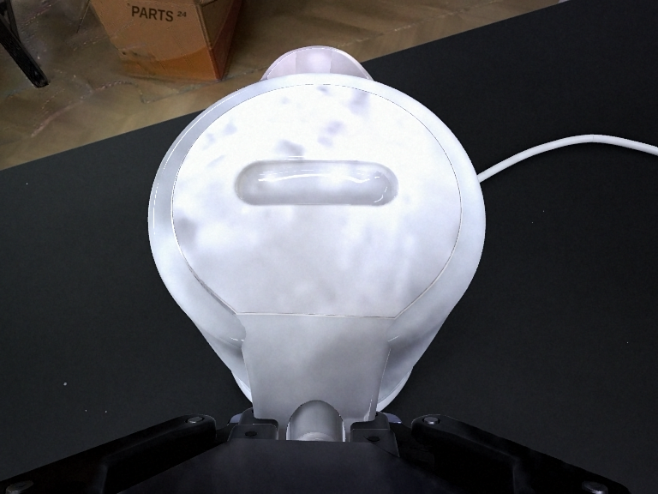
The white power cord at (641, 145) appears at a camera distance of 384 mm.
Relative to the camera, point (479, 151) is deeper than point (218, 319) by 249 mm.
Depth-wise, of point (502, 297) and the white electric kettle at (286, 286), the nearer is the white electric kettle at (286, 286).
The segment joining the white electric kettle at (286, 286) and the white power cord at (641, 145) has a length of 386 mm.
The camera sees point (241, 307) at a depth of 142 mm.
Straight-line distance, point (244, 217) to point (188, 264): 25 mm.
